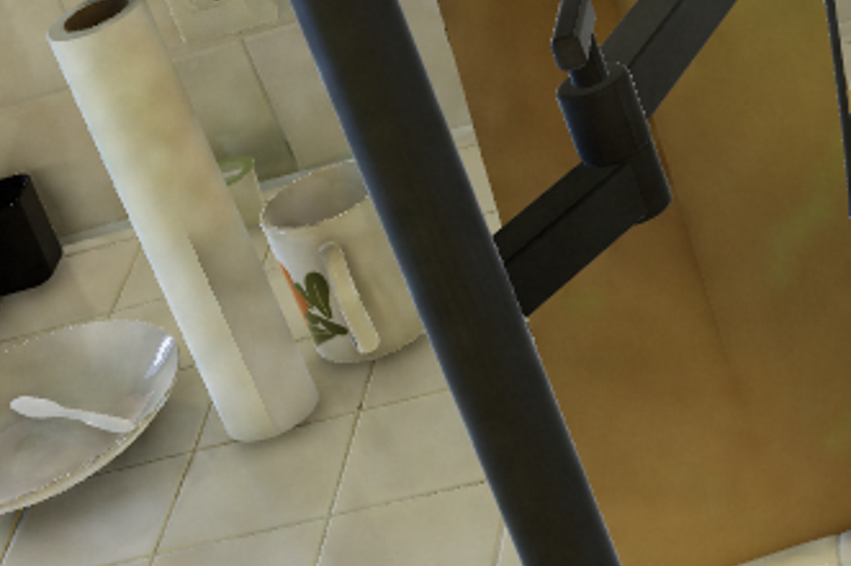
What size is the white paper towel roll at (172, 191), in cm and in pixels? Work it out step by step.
Real size ≈ 28.4 cm
Endpoints: (88, 0), (280, 432)
Size in the image = √((280 − 88)² + (432 − 0)²) = 473 px
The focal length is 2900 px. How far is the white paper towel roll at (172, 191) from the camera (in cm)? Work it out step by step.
Depth = focal length × real size / size in the image = 2900 × 28.4 / 473 = 174.1 cm
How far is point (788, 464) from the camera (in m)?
1.426
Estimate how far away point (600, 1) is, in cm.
136.8
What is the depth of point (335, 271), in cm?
173.5
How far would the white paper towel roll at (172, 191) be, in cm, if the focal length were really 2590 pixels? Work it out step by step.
Depth = focal length × real size / size in the image = 2590 × 28.4 / 473 = 155.5 cm
